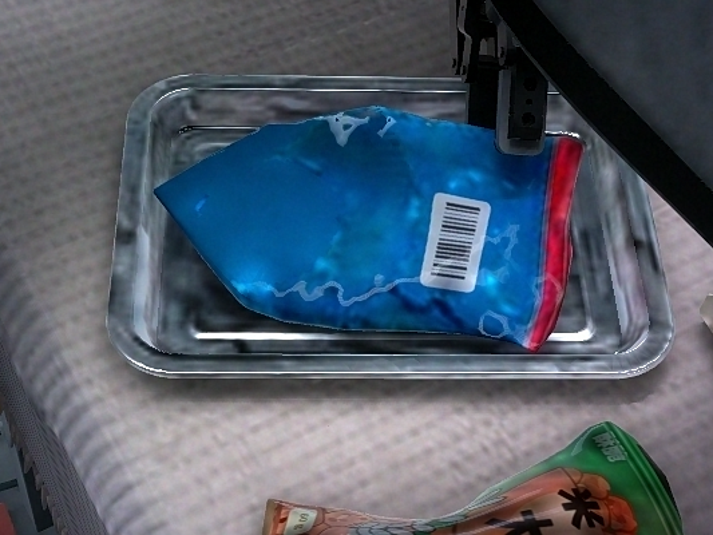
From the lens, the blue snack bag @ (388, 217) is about 66.0 cm away.
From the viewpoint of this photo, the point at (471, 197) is 66.4 cm away.
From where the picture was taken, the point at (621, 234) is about 68.5 cm away.
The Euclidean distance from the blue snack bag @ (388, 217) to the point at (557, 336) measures 9.4 cm.
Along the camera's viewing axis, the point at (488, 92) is 70.0 cm out.
